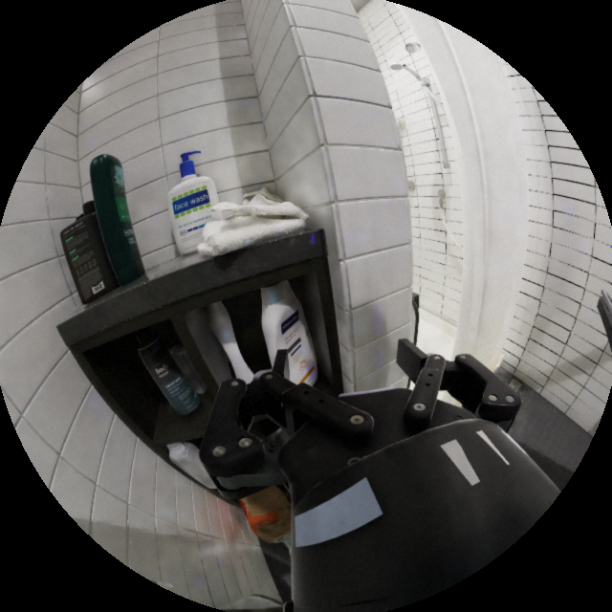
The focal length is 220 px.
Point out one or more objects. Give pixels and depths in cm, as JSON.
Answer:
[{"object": "dark body wash bottle", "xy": [160, 361], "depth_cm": 31.5}, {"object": "tall dark green bottle", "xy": [119, 213], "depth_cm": 22.7}, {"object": "white folded cloth", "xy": [218, 233], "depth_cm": 24.1}, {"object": "dark brown bottle", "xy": [99, 278], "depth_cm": 23.8}]

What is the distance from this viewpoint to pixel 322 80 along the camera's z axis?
17.1 centimetres

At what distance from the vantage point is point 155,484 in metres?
0.257

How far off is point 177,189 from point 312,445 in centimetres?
42.6

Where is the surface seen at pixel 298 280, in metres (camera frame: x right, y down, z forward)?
(-0.013, -0.047, 0.405)

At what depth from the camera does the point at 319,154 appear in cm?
21.9

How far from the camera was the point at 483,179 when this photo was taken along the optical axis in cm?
49.9

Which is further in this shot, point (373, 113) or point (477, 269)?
point (477, 269)

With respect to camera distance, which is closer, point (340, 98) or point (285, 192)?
point (340, 98)

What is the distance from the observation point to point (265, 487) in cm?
6.6

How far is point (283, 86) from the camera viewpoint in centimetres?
21.5

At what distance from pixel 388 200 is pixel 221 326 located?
0.319 meters

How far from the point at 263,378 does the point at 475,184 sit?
2.804 feet

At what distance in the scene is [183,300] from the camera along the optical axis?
0.251 m

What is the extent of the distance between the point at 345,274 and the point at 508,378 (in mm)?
1343

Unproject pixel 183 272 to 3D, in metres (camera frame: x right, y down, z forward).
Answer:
(-0.151, -0.042, 0.237)

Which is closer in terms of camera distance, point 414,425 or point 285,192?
point 414,425

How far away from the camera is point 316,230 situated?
279mm
